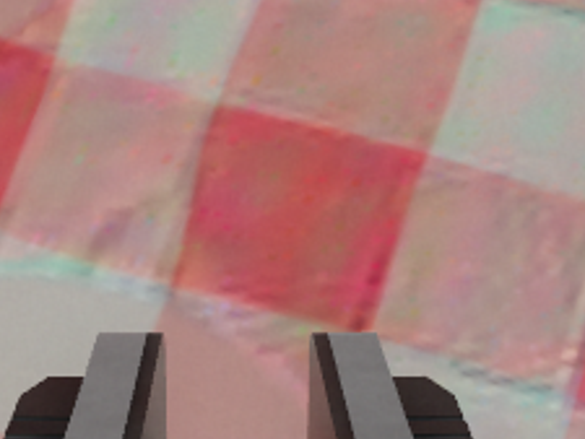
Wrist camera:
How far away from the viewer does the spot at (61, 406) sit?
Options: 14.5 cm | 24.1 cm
14.5 cm
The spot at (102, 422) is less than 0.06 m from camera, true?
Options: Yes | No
No
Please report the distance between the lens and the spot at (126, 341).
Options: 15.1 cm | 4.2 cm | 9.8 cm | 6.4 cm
15.1 cm
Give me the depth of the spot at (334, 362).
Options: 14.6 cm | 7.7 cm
14.6 cm
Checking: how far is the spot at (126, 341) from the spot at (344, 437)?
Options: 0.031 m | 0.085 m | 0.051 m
0.031 m
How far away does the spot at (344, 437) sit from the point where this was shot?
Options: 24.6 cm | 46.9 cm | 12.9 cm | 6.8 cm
12.9 cm
